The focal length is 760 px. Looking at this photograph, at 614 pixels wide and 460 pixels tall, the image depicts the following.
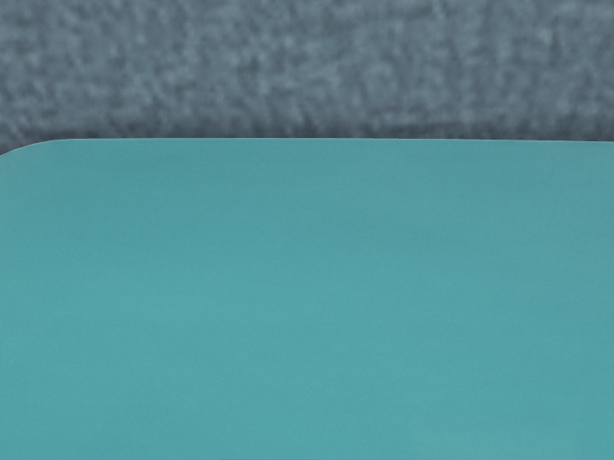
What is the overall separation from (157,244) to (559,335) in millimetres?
54

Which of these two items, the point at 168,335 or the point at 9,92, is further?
the point at 9,92

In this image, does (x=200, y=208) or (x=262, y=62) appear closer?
(x=200, y=208)

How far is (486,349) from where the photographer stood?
0.083 metres

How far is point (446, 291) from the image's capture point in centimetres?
9.4

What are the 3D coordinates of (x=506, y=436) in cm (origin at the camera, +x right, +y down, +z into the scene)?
(1.9, 1.9, 7.1)

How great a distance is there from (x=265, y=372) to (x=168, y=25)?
9.0 centimetres

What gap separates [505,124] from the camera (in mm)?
157

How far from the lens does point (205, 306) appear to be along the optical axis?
0.299 ft

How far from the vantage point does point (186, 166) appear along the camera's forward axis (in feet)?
0.432

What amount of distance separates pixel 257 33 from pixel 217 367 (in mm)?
86

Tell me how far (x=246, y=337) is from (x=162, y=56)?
8.3 centimetres

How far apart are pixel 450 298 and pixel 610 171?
0.055 m

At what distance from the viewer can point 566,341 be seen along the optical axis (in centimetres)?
8.5

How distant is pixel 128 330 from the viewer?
87 millimetres

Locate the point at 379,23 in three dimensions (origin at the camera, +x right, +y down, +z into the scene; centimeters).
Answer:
(1.4, -4.0, 14.8)

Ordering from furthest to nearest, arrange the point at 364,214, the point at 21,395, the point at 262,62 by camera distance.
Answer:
the point at 262,62, the point at 364,214, the point at 21,395

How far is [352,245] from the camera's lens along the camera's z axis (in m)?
0.105

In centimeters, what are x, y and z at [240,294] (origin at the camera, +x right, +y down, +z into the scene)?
(-0.8, 0.8, 9.3)

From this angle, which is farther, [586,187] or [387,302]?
[586,187]

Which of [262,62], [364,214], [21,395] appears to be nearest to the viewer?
[21,395]

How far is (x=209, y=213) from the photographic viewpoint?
115 millimetres

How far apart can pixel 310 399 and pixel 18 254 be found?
0.164 ft
